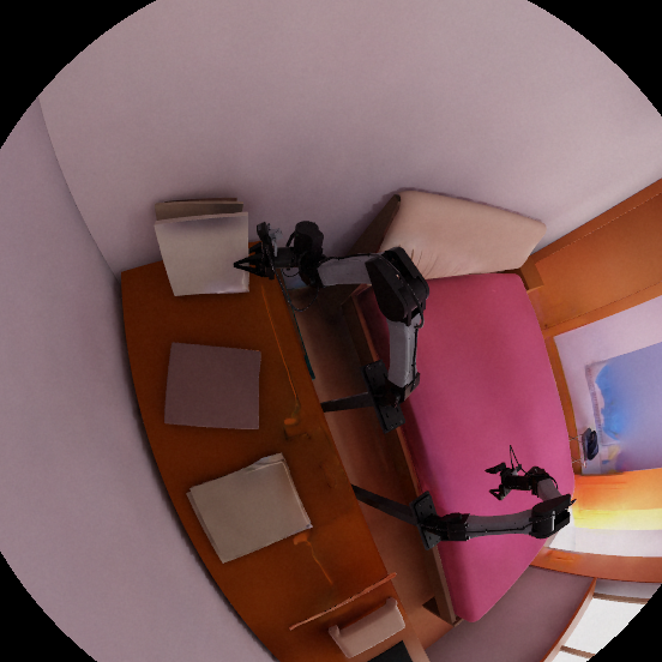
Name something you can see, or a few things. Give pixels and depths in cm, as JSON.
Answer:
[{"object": "long beige cushion", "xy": [433, 241], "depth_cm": 103.4}, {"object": "black rectangular sheet", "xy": [391, 654], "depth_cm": 48.4}, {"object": "book", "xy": [209, 251], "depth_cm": 59.7}]

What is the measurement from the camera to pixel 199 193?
0.567 m

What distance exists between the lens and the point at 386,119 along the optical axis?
52.2 cm

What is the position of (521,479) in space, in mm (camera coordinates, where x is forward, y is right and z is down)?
(705, 680, 520)

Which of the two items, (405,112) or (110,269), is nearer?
(405,112)

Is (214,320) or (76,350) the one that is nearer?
(76,350)

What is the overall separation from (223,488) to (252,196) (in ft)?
2.498

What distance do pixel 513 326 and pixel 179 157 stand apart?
1857 millimetres

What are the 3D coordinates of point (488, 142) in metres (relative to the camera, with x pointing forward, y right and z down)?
(0.647, 0.507, -0.638)

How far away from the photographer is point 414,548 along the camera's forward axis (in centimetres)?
127.0

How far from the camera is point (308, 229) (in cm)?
62.3

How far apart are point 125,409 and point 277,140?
73.0cm

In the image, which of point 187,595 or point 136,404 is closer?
point 187,595

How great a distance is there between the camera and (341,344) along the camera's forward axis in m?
1.540

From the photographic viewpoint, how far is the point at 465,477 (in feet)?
3.303

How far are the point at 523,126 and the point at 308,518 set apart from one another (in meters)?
1.378

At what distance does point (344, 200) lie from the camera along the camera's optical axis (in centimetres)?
82.8

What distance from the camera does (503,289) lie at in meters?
1.564
